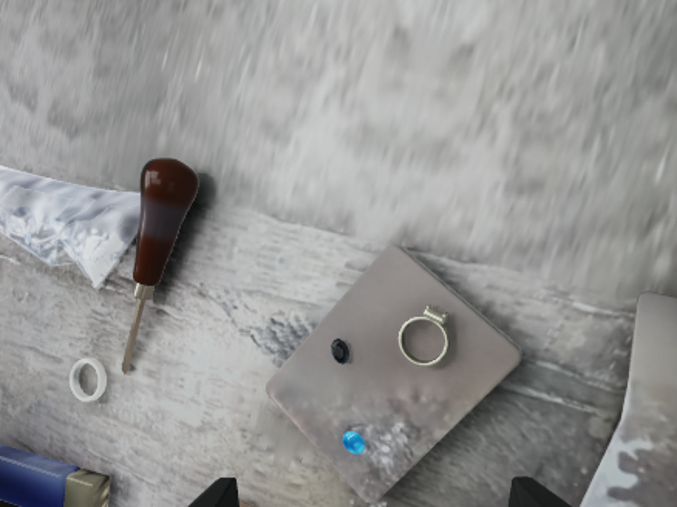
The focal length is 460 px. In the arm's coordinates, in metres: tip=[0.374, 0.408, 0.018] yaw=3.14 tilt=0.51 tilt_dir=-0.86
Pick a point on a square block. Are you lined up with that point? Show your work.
Square block: pixel (427, 399)
Where the gripper would land: (441, 402)
Error right in the image ≈ -0.005 m
Error up in the image ≈ 0.001 m
Image right, in the arm's axes = (cos(yaw), sin(yaw)) = (cos(3.14), sin(3.14)) = (-1.000, 0.002)
Image up, in the arm's axes = (-sin(yaw), cos(yaw)) = (-0.002, -1.000)
Move = error right × image right + error up × image up = -0.005 × (-1.000, 0.002) + 0.001 × (-0.002, -1.000) = (0.005, -0.001) m
Goal = tip + move = (0.374, 0.408) + (0.005, -0.001) = (0.379, 0.407) m
Distance to move = √(0.005² + (-0.001)²) = 0.005 m
Lined up (within 0.02 m)? 0.005 < 0.02, so yes
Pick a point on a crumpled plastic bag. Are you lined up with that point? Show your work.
Crumpled plastic bag: pixel (27, 214)
Where the gripper would land: (441, 402)
Error right in the image ≈ -0.221 m
Error up in the image ≈ 0.081 m
Image right, in the arm's axes = (cos(yaw), sin(yaw)) = (cos(3.14), sin(3.14)) = (-1.000, 0.002)
Image up, in the arm's axes = (-sin(yaw), cos(yaw)) = (-0.002, -1.000)
Move = error right × image right + error up × image up = -0.221 × (-1.000, 0.002) + 0.081 × (-0.002, -1.000) = (0.221, -0.081) m
Goal = tip + move = (0.374, 0.408) + (0.221, -0.081) = (0.595, 0.327) m
Distance to move = √(0.221² + (-0.081)²) = 0.235 m
Lined up (within 0.02 m)? 0.235 ≥ 0.02, so no
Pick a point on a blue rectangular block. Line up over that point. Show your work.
Blue rectangular block: pixel (73, 503)
Where the gripper would land: (441, 402)
Error right in the image ≈ -0.174 m
Error up in the image ≈ -0.061 m
Image right, in the arm's axes = (cos(yaw), sin(yaw)) = (cos(3.14), sin(3.14)) = (-1.000, 0.002)
Image up, in the arm's axes = (-sin(yaw), cos(yaw)) = (-0.002, -1.000)
Move = error right × image right + error up × image up = -0.174 × (-1.000, 0.002) + (-0.061) × (-0.002, -1.000) = (0.174, 0.061) m
Goal = tip + move = (0.374, 0.408) + (0.174, 0.061) = (0.548, 0.469) m
Distance to move = √(0.174² + 0.061²) = 0.184 m
Lined up to begin with (within 0.02 m)? 0.184 ≥ 0.02, so no
